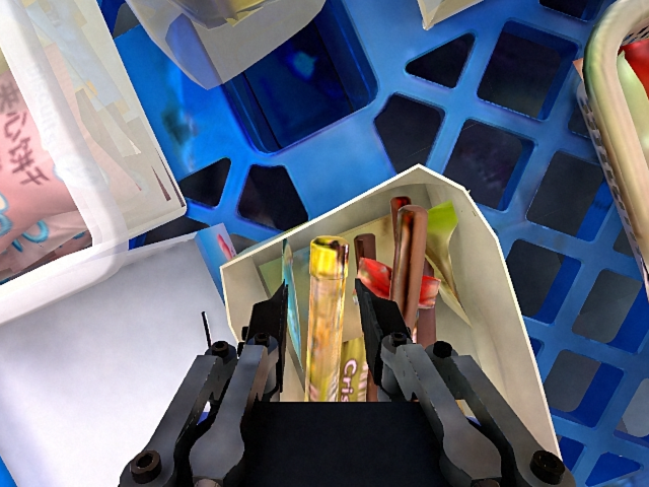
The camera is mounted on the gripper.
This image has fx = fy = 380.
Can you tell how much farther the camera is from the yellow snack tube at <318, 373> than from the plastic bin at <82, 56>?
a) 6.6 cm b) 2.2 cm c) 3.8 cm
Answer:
a) 6.6 cm
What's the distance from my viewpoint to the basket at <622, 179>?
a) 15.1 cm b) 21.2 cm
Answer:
b) 21.2 cm
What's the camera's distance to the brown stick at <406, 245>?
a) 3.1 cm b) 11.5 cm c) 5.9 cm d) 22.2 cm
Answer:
d) 22.2 cm
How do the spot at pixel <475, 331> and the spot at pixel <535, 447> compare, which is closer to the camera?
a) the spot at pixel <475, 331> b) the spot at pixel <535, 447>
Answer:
b) the spot at pixel <535, 447>
